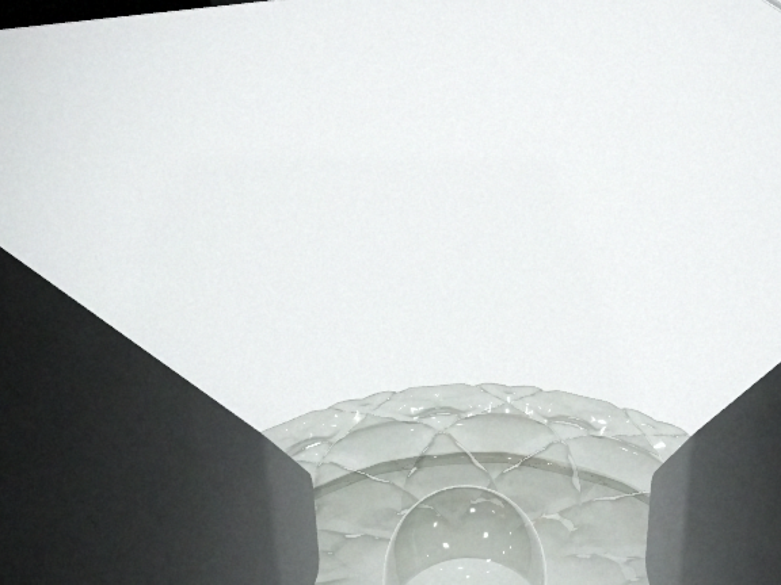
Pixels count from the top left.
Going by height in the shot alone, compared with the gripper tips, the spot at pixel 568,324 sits higher.
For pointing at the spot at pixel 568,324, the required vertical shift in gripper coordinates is down.
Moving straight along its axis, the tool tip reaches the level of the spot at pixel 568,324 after 87 mm.
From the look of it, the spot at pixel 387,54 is 272 mm from the camera.
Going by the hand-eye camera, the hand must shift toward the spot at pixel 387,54 up.
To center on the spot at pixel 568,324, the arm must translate right.
